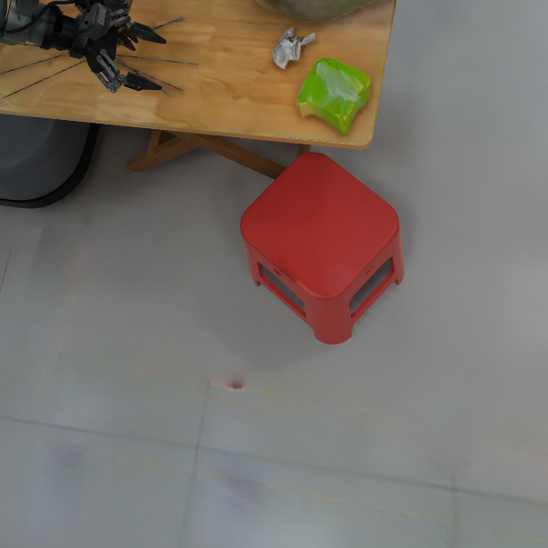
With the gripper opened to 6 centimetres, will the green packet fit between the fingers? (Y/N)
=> N
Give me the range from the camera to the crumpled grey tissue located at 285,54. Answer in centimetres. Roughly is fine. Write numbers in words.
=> One hundred twenty-four centimetres
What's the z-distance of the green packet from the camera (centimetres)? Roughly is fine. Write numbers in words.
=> One hundred eighteen centimetres
